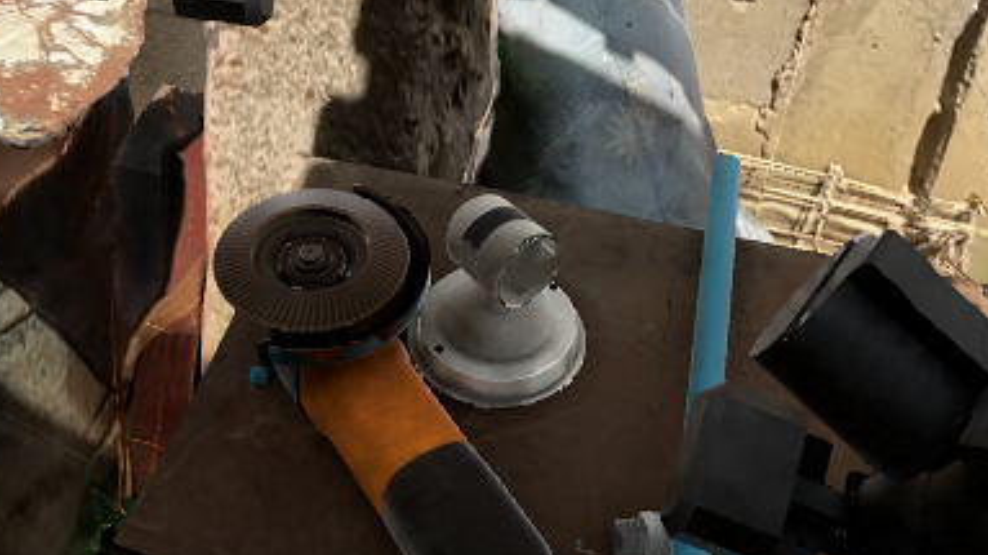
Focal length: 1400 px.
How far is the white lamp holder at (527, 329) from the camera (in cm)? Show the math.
True size ≈ 10.1 cm
Opposite edges: (436, 282), (585, 341)
Apparent size = √((585 - 436)² + (341 - 282)²) = 160 px
Depth = focal length × true size / apparent size = 1400 × 10.1 / 160 = 88.4 cm
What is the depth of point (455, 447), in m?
0.748
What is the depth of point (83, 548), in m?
1.530
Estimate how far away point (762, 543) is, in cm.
52.2
